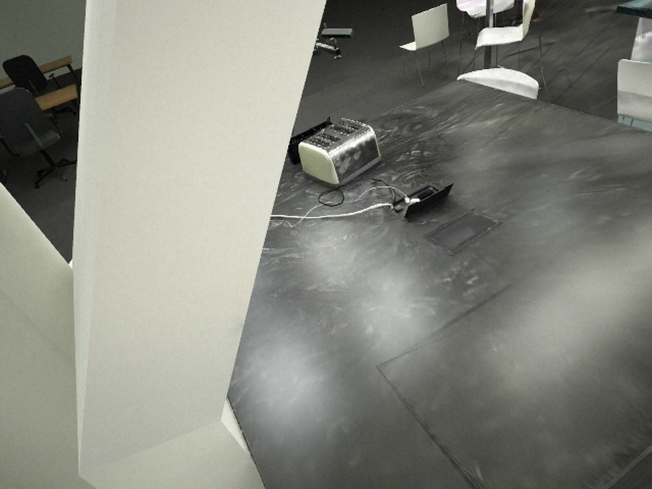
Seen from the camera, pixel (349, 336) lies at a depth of 1.22 m.
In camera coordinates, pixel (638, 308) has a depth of 1.08 m.
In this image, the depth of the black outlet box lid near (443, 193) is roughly 1.57 m.
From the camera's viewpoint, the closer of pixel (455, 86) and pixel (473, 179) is pixel (473, 179).
